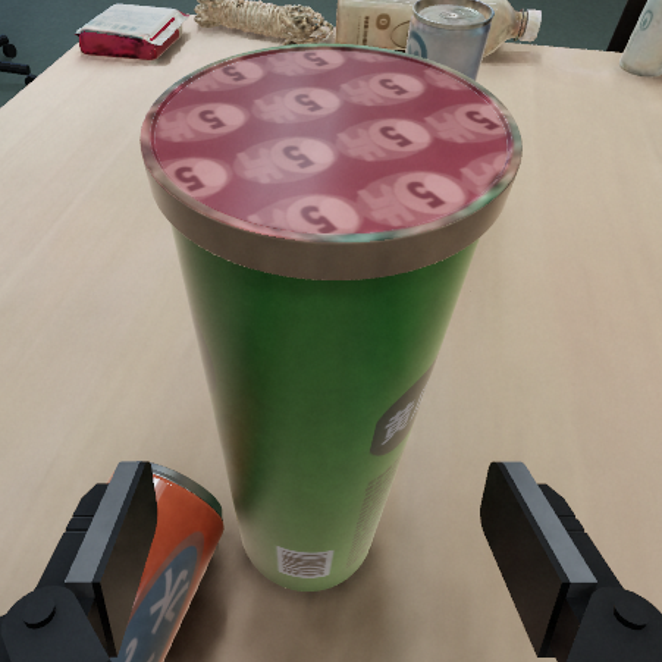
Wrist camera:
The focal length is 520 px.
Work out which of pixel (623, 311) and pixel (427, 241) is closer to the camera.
pixel (427, 241)
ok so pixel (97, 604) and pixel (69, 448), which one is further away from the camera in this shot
pixel (69, 448)
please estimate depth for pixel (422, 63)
4.6 inches
